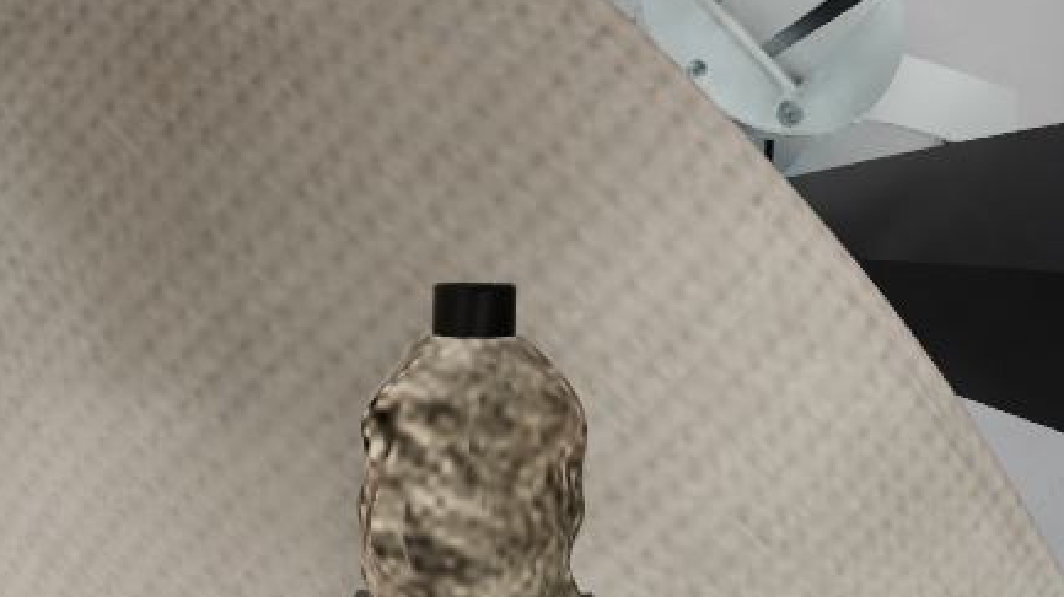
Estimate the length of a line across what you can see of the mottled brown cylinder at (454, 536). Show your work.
True span ≈ 3.7 cm
Endpoints: (361, 541), (579, 530)
Span in pixels = sqrt((579 - 361)^2 + (541 - 530)^2) = 218 px
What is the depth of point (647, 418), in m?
0.226
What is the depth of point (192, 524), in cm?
23.0
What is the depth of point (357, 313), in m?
0.219
